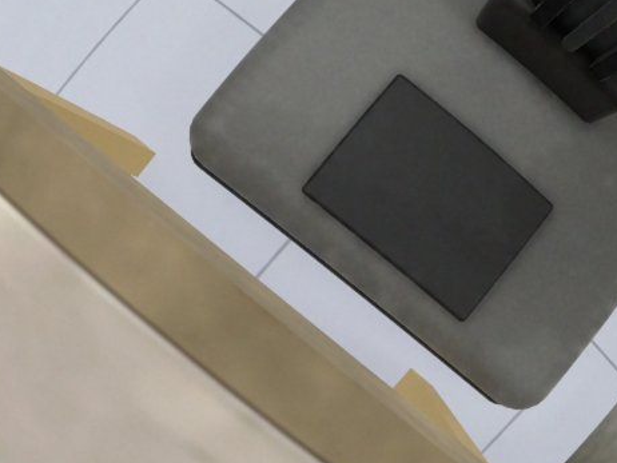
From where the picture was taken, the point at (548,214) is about 0.503 metres away.
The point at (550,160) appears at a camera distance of 0.510 metres.
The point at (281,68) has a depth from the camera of 0.520 metres.
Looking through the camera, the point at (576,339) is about 0.507 metres away.
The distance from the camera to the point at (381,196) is 0.508 metres.
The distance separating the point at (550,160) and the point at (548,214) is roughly 0.055 metres.
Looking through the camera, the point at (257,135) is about 0.520 metres away.
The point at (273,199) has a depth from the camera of 0.526 metres.
